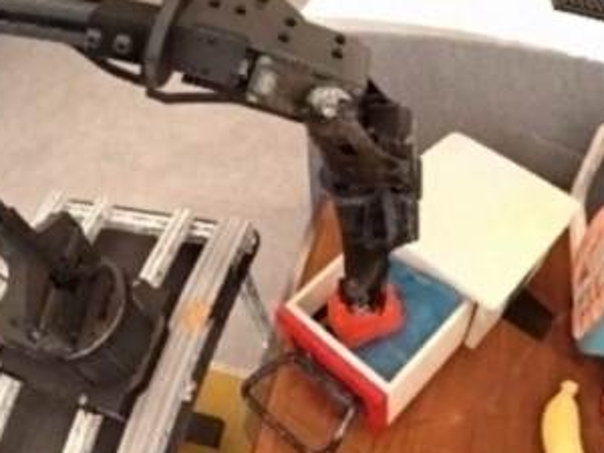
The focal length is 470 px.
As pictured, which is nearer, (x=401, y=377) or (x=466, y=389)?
(x=401, y=377)

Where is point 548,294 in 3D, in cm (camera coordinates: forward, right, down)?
(43.7, 25.3, 6.6)

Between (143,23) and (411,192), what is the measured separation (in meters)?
0.15

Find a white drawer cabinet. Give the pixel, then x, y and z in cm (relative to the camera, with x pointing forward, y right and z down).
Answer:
(510, 228), at (37.3, 17.5, -0.2)

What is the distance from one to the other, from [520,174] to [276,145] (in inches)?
51.58

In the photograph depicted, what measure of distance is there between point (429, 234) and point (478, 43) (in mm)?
274

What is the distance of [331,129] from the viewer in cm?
20.5

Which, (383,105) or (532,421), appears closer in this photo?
(383,105)

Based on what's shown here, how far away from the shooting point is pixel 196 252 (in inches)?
22.48

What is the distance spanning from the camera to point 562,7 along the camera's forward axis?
2.458 ft

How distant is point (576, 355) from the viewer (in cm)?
39.0

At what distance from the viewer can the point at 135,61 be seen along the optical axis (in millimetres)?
192

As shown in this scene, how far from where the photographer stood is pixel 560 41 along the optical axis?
0.68 m

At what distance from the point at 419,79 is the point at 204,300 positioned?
35.4 cm

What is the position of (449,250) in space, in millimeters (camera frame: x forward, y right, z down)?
(366, 118, 18)

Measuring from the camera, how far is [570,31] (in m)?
0.70

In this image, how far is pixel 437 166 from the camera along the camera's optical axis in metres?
0.43

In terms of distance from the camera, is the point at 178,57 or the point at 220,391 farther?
the point at 220,391
